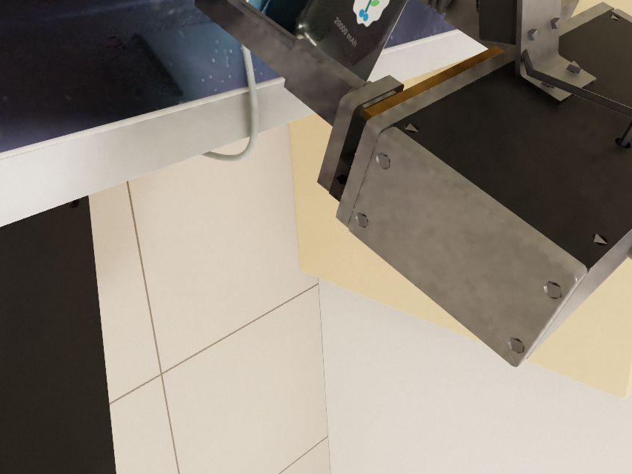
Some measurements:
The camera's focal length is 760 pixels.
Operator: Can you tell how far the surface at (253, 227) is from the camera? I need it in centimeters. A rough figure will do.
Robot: I'd estimate 155 cm.
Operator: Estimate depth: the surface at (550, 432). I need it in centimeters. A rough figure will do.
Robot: That's 144 cm.
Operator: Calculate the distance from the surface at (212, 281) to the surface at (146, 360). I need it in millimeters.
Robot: Best guess: 198 mm.
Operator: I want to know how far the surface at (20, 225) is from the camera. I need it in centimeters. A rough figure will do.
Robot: 81 cm.
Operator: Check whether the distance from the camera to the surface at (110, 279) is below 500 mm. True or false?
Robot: false
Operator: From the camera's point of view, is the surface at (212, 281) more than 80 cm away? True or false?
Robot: true
